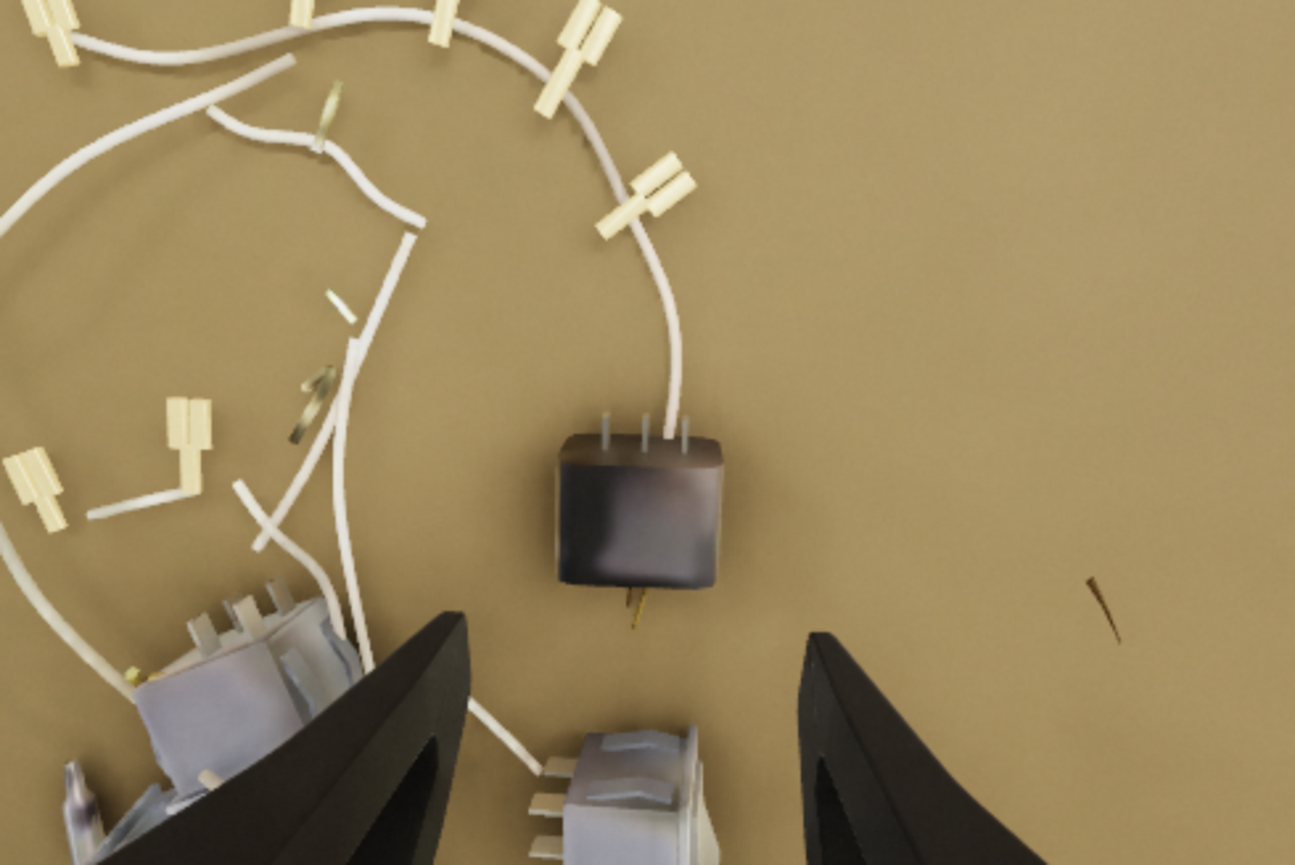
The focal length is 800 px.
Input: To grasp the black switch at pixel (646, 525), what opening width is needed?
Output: 2.8 cm
